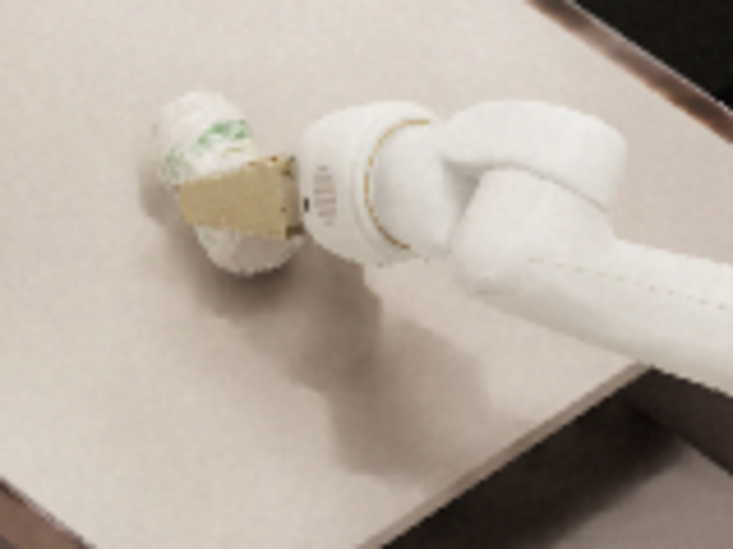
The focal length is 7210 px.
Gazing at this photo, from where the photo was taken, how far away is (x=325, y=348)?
431.3cm

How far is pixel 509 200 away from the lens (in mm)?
4116

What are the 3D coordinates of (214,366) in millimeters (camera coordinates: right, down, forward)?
(-91, 55, 4289)

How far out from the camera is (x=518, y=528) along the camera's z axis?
4511 millimetres

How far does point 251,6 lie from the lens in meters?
4.534

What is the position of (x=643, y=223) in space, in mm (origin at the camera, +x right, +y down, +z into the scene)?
(170, -31, 4430)

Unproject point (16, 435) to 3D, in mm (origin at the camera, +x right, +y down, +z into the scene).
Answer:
(-205, 95, 4225)

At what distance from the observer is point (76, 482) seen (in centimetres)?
420.3

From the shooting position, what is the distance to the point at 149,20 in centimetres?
451.2

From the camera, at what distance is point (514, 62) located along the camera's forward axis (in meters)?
4.527

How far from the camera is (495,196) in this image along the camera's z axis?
4.122 metres

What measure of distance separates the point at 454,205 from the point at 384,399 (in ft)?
0.552

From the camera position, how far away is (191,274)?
4.346 meters

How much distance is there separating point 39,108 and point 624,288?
1.560 ft
